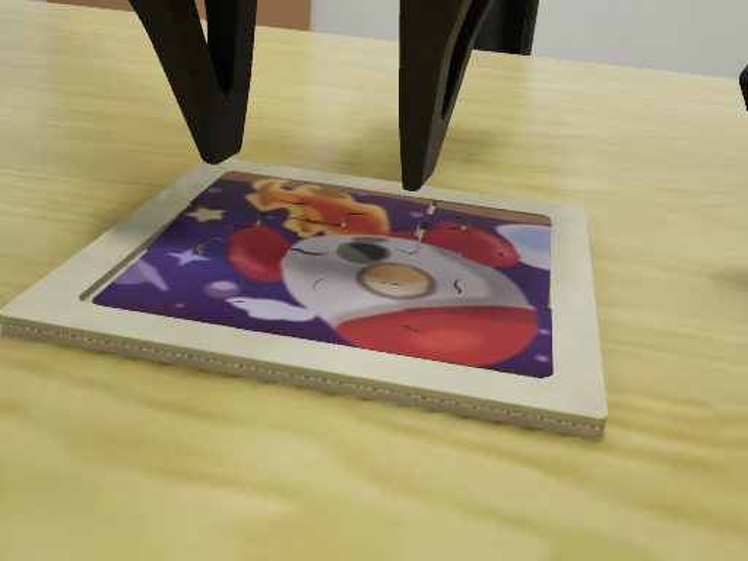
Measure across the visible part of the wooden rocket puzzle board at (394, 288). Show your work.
Real size ≈ 11.0 cm
Opposite edges: (99, 236), (597, 324)
Size in the image = √((597 - 99)² + (324 - 236)²) = 506 px
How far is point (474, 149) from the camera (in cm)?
30.1
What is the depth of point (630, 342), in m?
0.176
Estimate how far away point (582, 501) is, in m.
0.127
